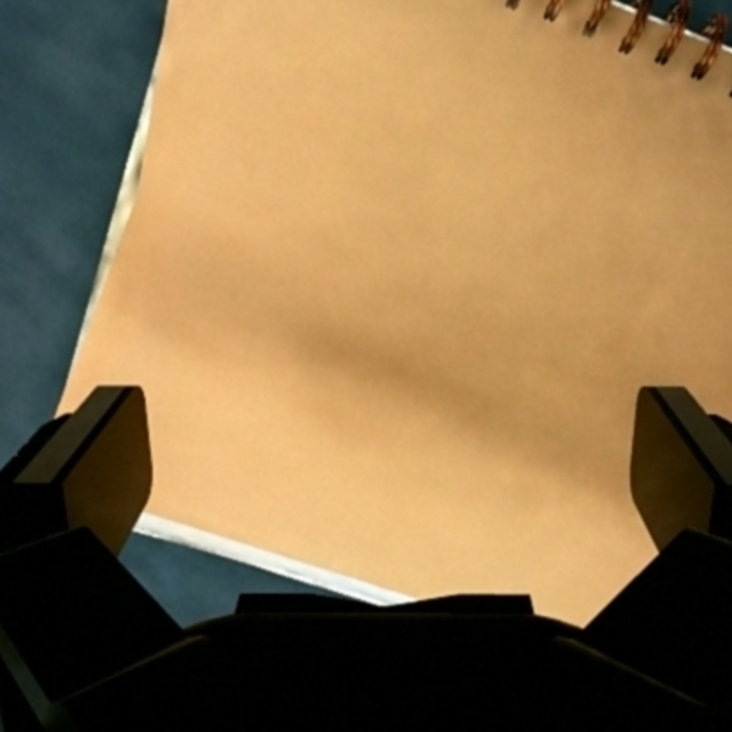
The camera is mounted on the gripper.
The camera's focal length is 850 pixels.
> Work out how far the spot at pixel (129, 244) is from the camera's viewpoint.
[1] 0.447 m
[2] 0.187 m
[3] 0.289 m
[2]
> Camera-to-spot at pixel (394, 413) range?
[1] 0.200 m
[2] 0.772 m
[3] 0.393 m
[1]
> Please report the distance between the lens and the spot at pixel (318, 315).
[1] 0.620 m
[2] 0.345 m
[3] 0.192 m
[3]
